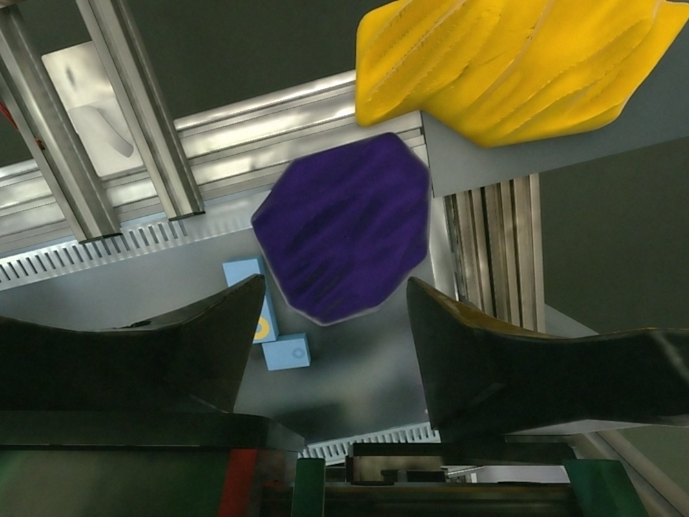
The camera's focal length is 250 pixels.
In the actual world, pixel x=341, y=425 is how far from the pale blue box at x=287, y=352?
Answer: 156 millimetres.
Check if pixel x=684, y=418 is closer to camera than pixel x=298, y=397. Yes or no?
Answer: Yes.
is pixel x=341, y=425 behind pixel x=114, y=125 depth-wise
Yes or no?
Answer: Yes.
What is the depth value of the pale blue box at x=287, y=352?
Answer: 334 millimetres.
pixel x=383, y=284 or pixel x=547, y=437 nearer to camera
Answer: Pixel x=547, y=437.
